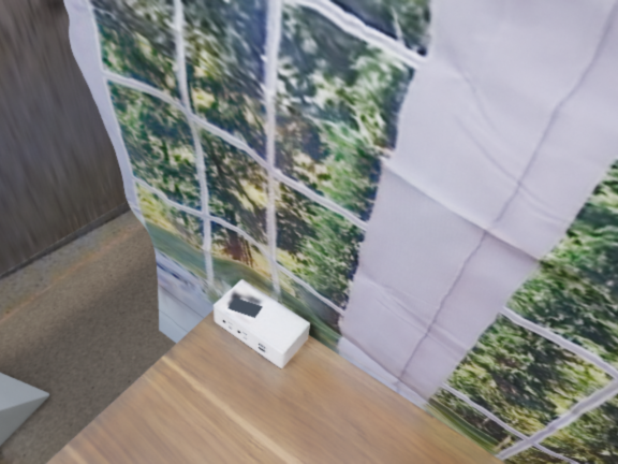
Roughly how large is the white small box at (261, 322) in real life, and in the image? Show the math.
Physical size ~ 14.5 cm
Endpoints: (223, 295), (298, 348)
Size in pixels = sqrt((298 - 223)**2 + (348 - 295)**2) = 92 px
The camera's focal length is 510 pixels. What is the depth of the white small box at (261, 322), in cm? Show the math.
Distance from the camera = focal length * physical size / size in pixels = 510 * 14.5 / 92 = 80.4 cm
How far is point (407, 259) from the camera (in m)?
0.525
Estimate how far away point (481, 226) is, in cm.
42.6
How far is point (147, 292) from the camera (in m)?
1.907
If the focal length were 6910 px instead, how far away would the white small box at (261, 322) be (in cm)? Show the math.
Distance from the camera = focal length * physical size / size in pixels = 6910 * 14.5 / 92 = 1089.1 cm
